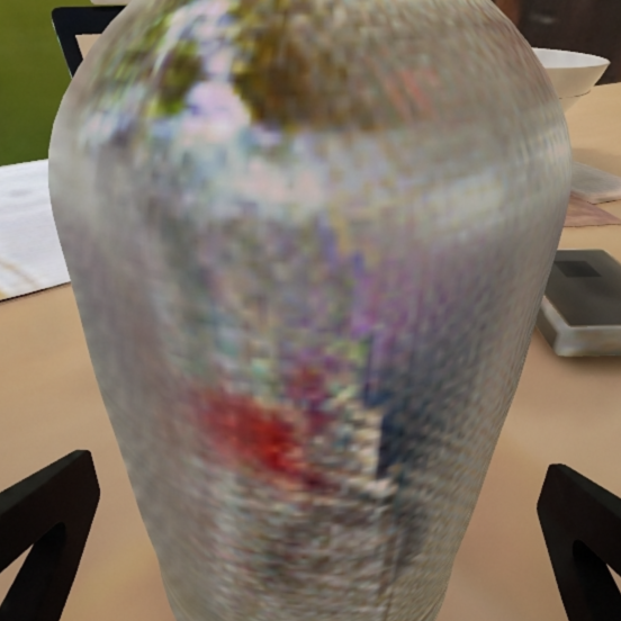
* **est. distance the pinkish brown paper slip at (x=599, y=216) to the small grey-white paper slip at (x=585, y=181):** 0.094 m
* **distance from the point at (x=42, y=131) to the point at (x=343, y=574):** 1.148 m
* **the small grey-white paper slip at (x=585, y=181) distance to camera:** 0.494 m
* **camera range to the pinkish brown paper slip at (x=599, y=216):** 0.419 m
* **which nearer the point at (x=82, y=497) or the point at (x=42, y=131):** the point at (x=82, y=497)
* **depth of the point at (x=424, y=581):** 0.073 m
